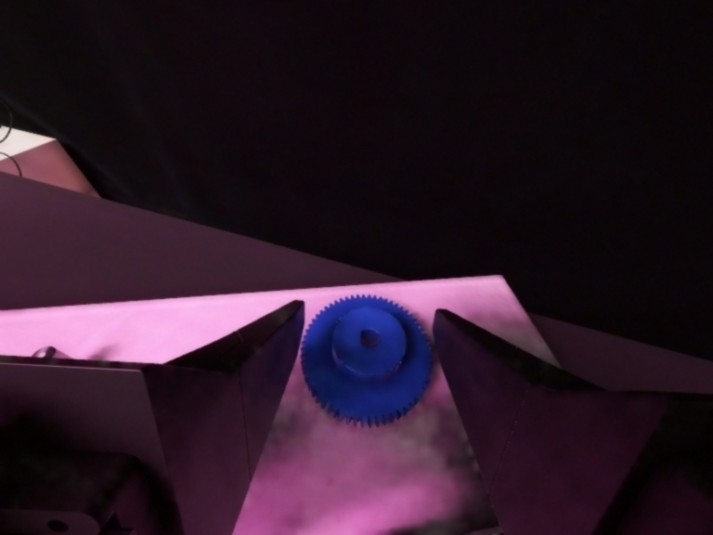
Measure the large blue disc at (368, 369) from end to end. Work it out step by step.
Physical size ~ 6.1 cm
Edges: (356, 297), (378, 427)
Apparent size = sqrt((378 - 356)**2 + (427 - 297)**2) = 132 px
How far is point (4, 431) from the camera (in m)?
0.037
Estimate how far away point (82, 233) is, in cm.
18.7
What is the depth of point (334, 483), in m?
0.100
